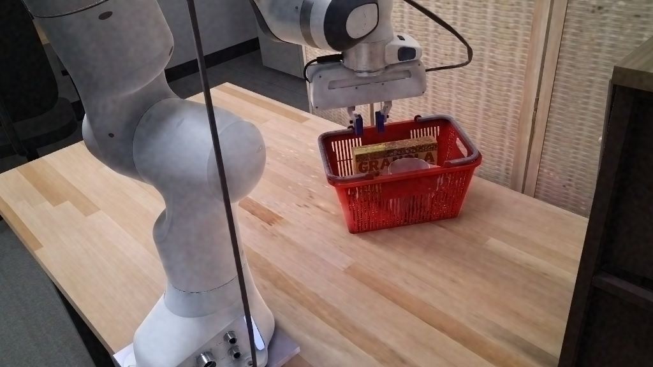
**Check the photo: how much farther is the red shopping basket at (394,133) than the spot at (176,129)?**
about 51.9 cm

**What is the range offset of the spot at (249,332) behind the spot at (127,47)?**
about 10.4 cm

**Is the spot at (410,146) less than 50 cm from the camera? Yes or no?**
no

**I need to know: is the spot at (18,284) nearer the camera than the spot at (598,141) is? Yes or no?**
no

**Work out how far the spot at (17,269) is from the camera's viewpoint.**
about 226.5 cm

